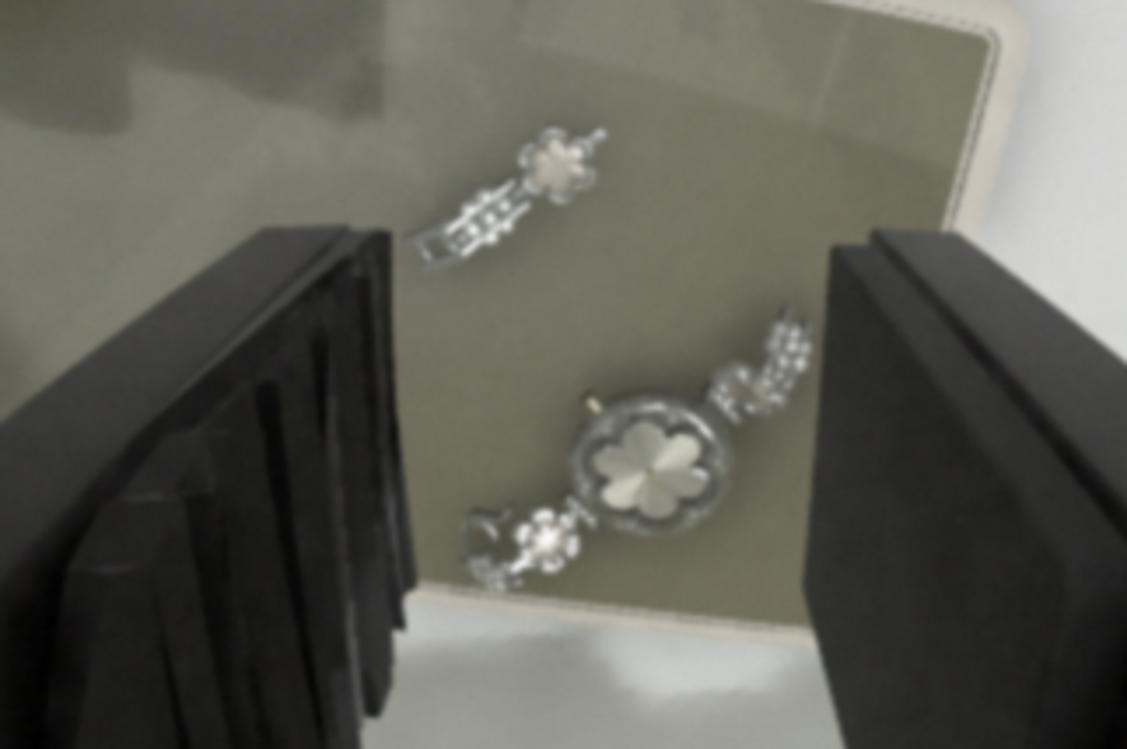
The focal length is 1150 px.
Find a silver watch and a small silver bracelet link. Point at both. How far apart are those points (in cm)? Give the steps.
Silver watch: at (642, 442), depth ≈ 19.4 cm
Small silver bracelet link: at (558, 180), depth ≈ 17.3 cm
Gap in the image plane ≈ 4.2 cm
Depth gap = 19.4 - 17.3 = 2.1 cm
Straight-line distance = √(gap in the image plane² + depth gap²) = √(4.2² + 2.1²) = 4.7 cm
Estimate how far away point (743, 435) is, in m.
0.202
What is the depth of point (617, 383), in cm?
19.7
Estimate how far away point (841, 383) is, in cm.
7.2
